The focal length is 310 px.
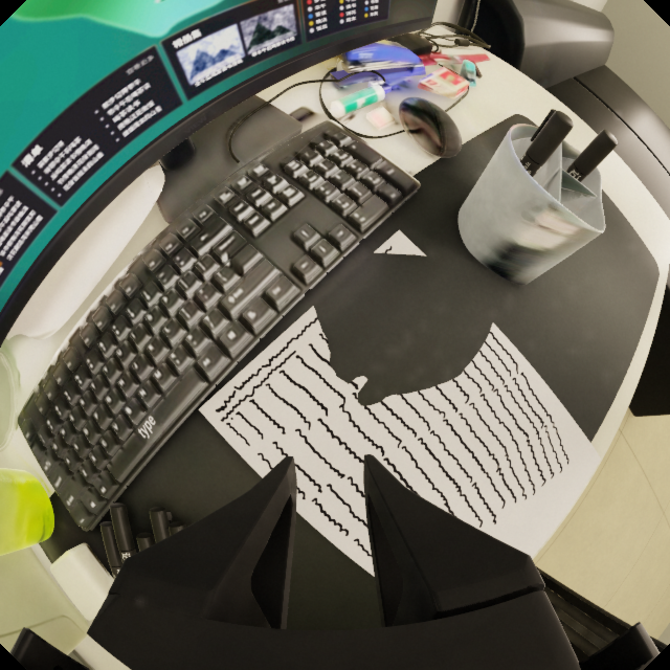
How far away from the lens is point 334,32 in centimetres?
17.4

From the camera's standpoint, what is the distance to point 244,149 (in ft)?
0.86

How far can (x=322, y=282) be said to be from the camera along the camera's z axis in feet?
0.78

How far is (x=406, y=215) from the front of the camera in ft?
0.84

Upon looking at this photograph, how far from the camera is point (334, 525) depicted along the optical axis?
0.20 m

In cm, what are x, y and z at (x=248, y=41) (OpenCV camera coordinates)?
(-5.8, -19.6, 13.9)

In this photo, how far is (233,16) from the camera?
114 millimetres

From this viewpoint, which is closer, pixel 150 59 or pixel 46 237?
pixel 150 59

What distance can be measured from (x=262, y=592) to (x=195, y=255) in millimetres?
226

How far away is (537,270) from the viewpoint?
21.0 centimetres

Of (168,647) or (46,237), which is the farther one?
(46,237)

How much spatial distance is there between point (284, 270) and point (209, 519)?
192mm

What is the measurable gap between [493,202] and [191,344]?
240 millimetres

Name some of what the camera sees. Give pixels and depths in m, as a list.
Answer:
- black marker (596, 155): 0.137 m
- black keyboard (115, 410): 0.195 m
- red white packet (453, 89): 0.292 m

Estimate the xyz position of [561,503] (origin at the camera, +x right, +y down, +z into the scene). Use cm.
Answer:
(20.4, 15.2, 20.2)

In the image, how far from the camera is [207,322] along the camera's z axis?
214 millimetres

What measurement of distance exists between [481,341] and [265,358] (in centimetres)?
16.8

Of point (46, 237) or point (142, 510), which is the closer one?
point (46, 237)
